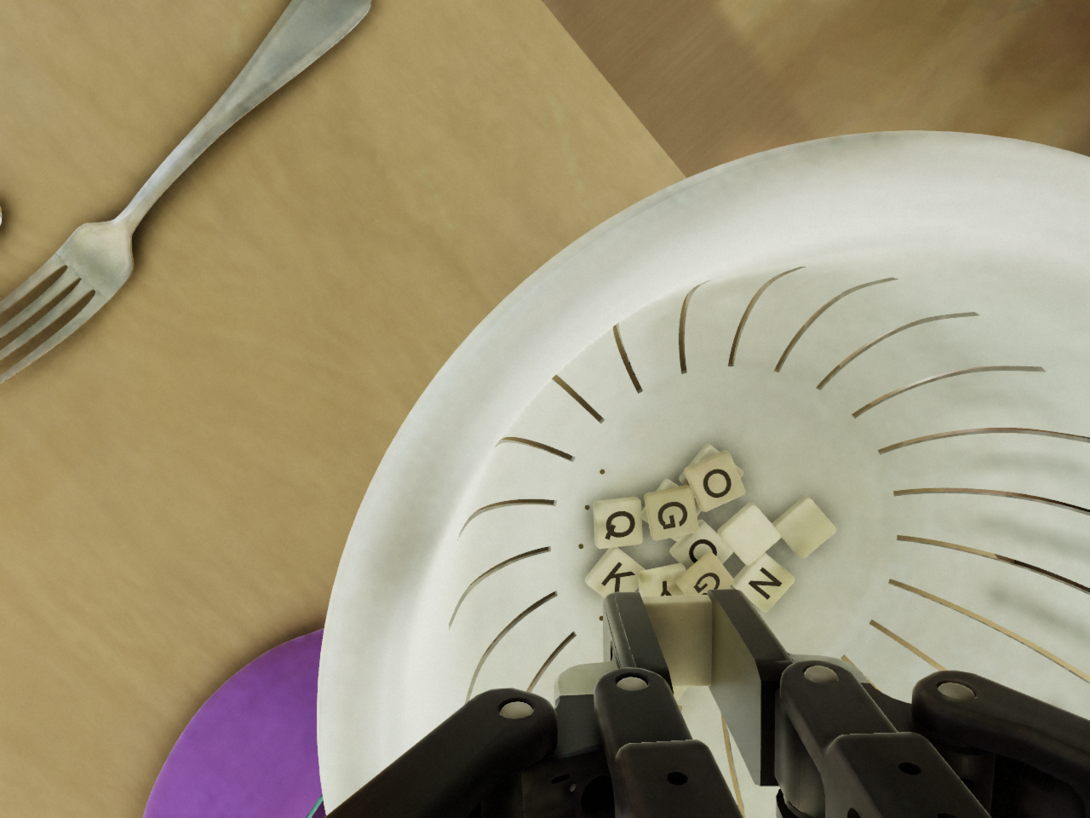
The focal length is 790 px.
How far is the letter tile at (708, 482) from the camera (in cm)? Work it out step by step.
Physical span ≈ 1.9 cm
Opposite edges: (693, 490), (737, 470)
Span in pixels = √((737 - 693)² + (490 - 470)²) = 48 px
Depth = focal length × physical span / span in pixels = 790 × 1.9 / 48 = 31.3 cm
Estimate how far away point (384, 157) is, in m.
0.308
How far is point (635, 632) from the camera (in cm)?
14.4
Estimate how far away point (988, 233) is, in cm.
17.3
